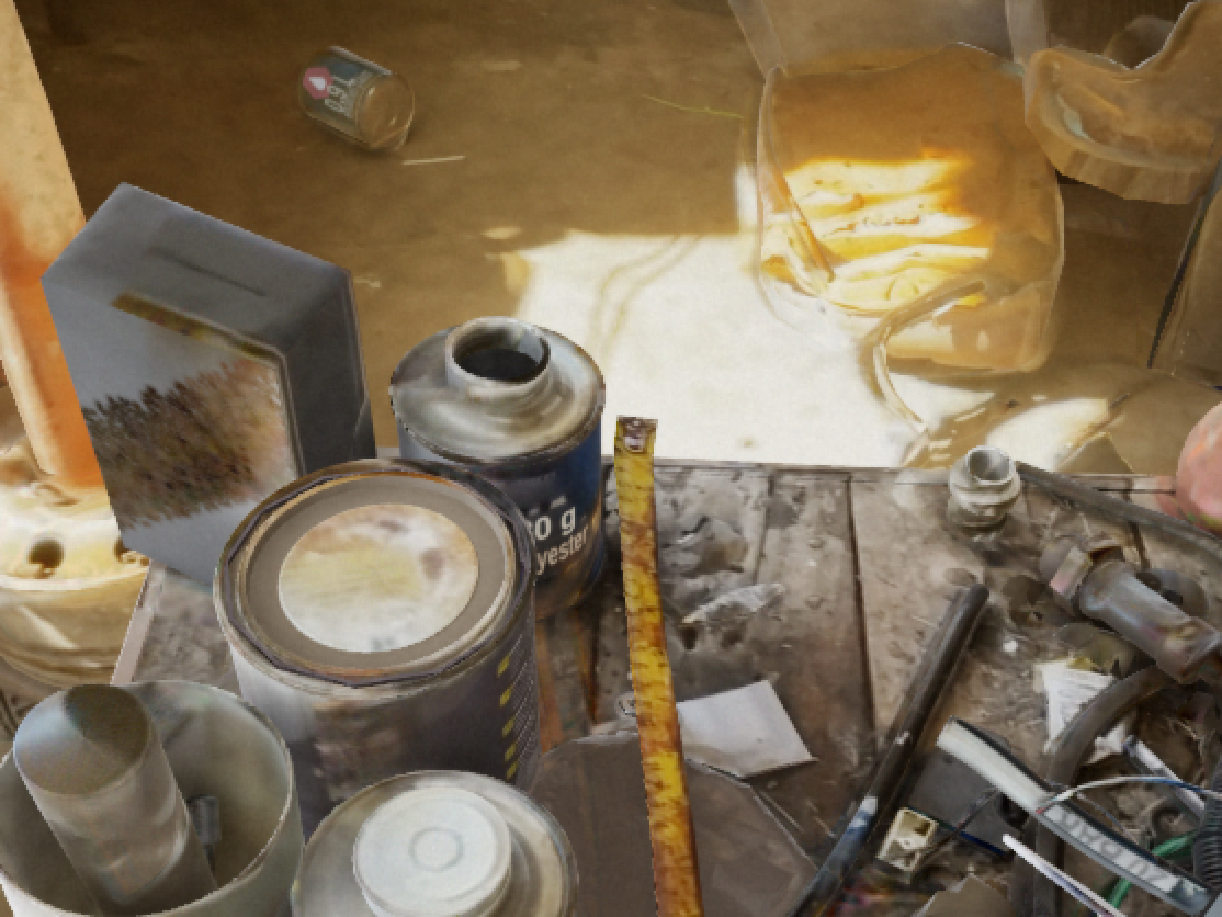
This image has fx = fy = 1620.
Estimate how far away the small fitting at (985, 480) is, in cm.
74.3
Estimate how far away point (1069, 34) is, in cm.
226.9
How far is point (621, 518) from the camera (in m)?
0.719
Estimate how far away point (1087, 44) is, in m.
2.264
